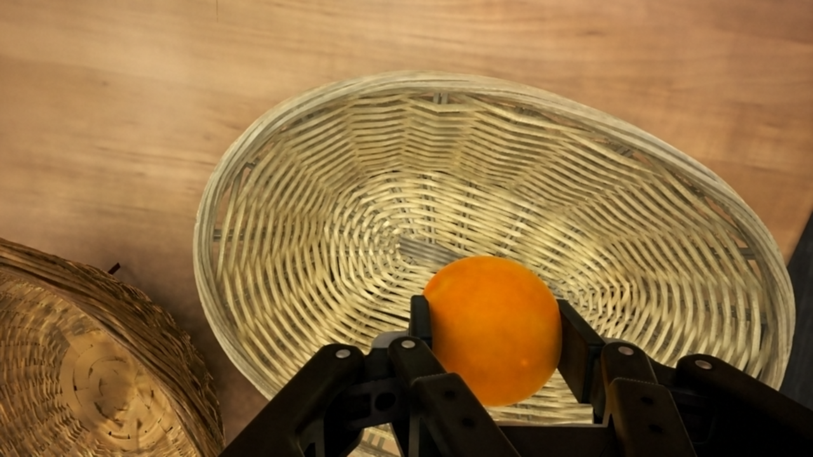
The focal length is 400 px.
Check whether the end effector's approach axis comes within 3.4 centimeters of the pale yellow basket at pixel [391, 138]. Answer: No.
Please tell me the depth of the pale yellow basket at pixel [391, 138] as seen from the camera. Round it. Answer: 16 centimeters.
